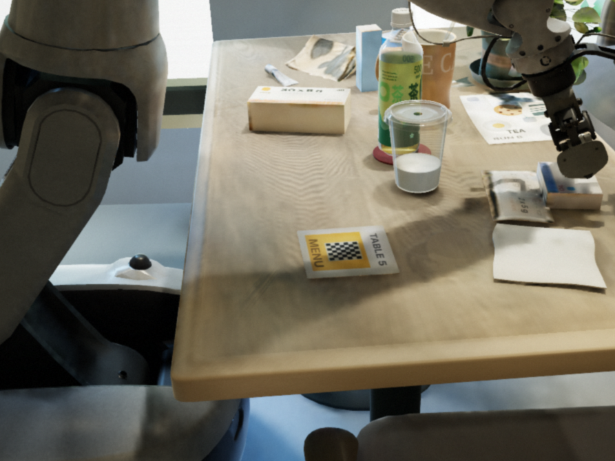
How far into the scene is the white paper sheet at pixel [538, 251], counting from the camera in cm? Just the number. 94
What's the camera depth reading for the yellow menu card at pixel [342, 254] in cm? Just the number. 95
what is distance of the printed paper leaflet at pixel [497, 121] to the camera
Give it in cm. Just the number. 130
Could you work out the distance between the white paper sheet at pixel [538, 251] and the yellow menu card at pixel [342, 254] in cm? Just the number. 23
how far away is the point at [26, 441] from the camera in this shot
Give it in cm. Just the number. 122
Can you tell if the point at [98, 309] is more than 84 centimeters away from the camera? yes
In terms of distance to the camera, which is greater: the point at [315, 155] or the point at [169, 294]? point at [169, 294]
